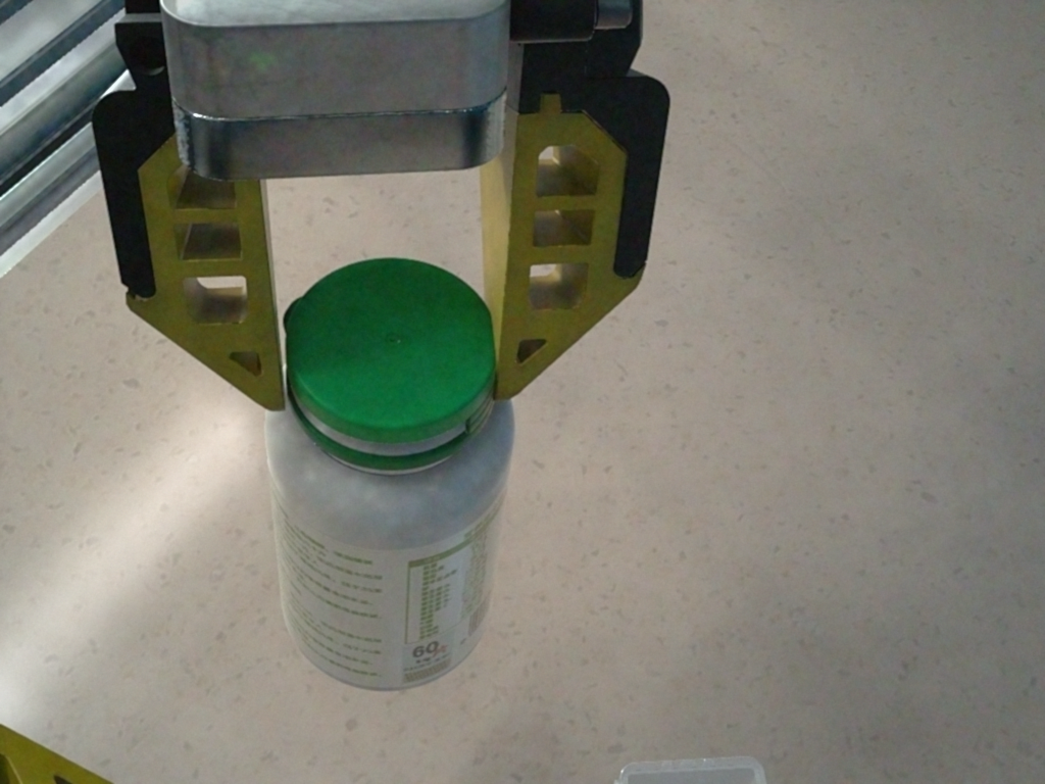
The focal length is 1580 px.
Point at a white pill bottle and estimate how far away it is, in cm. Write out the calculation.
Pixel: (423, 527)
Edge pixels: (267, 461), (508, 487)
Size in pixels = sqrt((508 - 267)**2 + (487 - 461)**2) = 242 px
Actual size ~ 4.8 cm
Depth = focal length * actual size / size in pixels = 1580 * 4.8 / 242 = 31.3 cm
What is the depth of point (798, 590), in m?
0.48
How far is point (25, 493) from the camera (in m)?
0.48
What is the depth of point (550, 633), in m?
0.46
